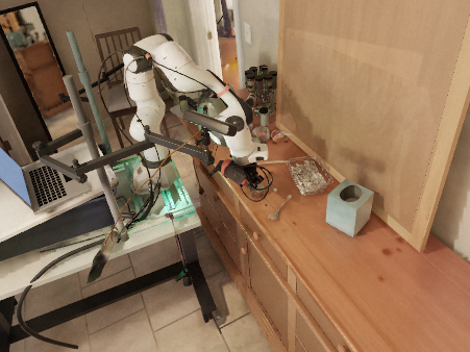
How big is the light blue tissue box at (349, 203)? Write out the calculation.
Actual size ≈ 17.0 cm
Edge pixels: (338, 228), (359, 185)
Size in the image = sqrt((359 - 338)^2 + (228 - 185)^2) = 48 px
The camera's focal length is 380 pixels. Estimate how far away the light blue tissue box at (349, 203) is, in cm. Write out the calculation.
Depth = focal length * actual size / size in the image = 380 * 17.0 / 48 = 134.6 cm
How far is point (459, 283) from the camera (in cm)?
114.2
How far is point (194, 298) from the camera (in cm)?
213.6
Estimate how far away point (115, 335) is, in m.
2.00
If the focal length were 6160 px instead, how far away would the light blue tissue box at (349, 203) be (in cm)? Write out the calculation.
Depth = focal length * actual size / size in the image = 6160 * 17.0 / 48 = 2181.7 cm
